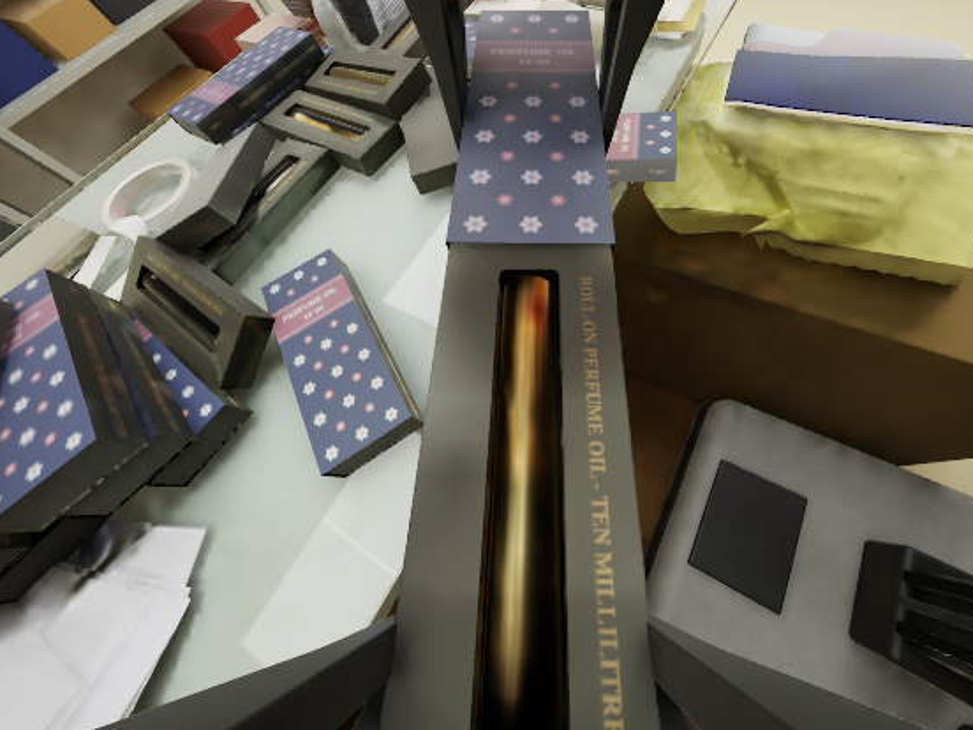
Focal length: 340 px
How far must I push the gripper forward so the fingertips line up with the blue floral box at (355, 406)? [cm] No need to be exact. 11 centimeters
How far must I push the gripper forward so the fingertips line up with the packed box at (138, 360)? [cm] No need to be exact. 13 centimeters
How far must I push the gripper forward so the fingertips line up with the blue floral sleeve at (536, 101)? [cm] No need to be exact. 4 centimeters
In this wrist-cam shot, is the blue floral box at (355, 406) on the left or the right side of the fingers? Left
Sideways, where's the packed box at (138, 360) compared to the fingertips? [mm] 265 millimeters to the left
